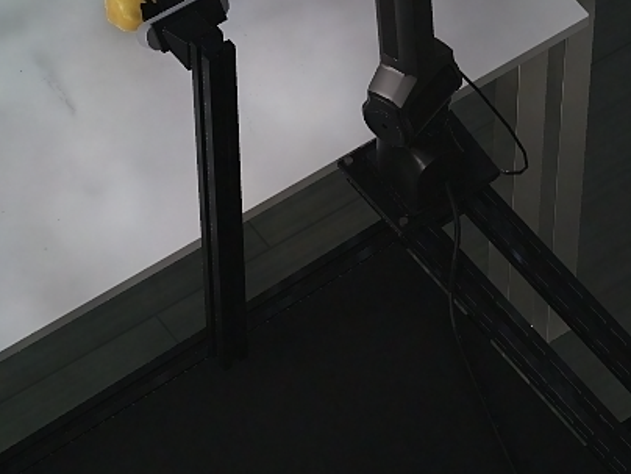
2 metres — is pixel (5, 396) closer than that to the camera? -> No
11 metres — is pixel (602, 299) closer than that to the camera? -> Yes
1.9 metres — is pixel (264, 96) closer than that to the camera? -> No
